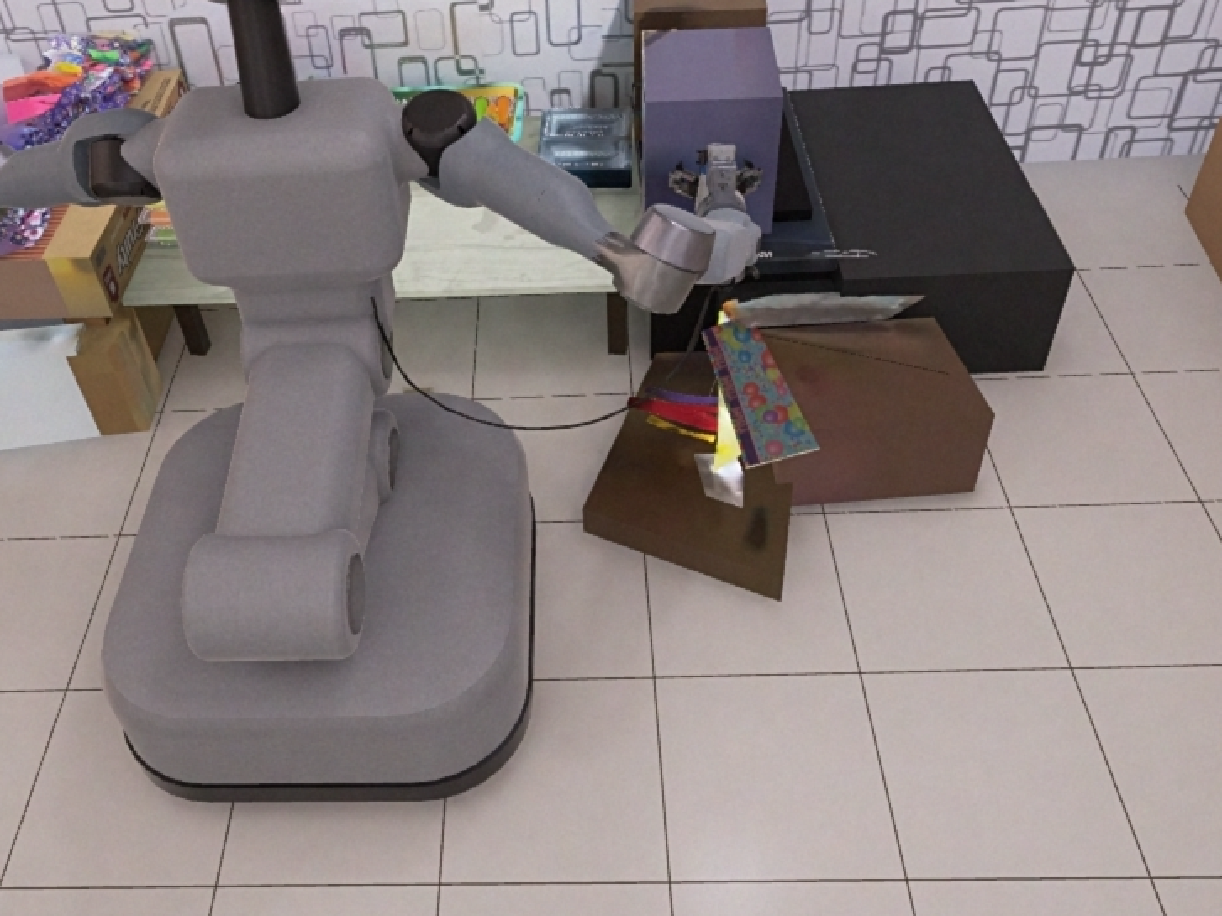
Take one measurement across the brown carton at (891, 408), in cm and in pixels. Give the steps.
Actual size: about 28.6 cm
Endpoints: (803, 415), (986, 401)
Size in pixels = sqrt((986 - 803)^2 + (415 - 401)^2) = 184 px
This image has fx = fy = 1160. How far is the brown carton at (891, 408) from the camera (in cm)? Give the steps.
Depth = focal length * actual size / size in pixels = 1160 * 28.6 / 184 = 180.3 cm
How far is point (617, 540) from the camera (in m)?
1.908
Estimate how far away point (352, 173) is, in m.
1.437
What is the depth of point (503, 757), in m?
1.581
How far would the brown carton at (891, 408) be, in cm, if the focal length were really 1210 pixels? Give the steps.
Depth = focal length * actual size / size in pixels = 1210 * 28.6 / 184 = 188.1 cm
